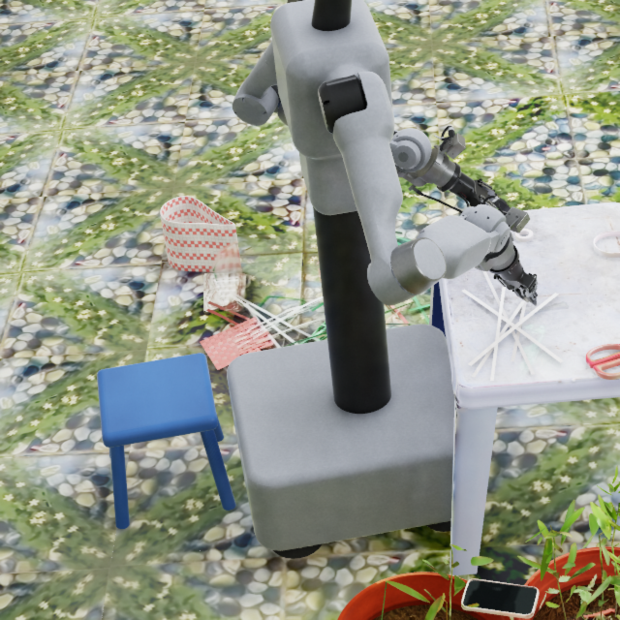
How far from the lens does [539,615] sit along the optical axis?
129.87 inches

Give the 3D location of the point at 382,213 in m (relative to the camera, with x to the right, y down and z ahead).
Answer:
(0.128, -0.171, 3.001)

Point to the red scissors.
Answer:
(606, 362)

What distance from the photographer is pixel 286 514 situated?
11.902 ft

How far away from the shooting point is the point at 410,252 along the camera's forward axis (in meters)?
2.941

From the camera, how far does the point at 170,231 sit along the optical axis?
4.654 metres

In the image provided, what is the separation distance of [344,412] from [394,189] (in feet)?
2.788

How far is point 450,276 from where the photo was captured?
10.208 ft

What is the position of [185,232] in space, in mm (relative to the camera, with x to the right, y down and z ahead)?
(-342, -214, 4639)

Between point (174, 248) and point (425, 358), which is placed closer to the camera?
point (425, 358)

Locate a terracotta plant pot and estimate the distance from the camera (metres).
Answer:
(559, 600), 3.320 metres

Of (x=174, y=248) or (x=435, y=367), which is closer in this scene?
(x=435, y=367)

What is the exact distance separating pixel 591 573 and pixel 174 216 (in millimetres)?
1877

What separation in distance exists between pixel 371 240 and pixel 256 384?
3.070 ft

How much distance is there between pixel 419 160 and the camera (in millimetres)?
3646

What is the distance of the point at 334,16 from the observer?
125.60 inches

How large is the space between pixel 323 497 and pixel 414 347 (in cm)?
47.9

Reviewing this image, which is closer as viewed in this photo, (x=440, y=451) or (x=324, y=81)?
(x=324, y=81)

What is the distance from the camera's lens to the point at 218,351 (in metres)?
4.396

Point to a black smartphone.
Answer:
[515, 601]
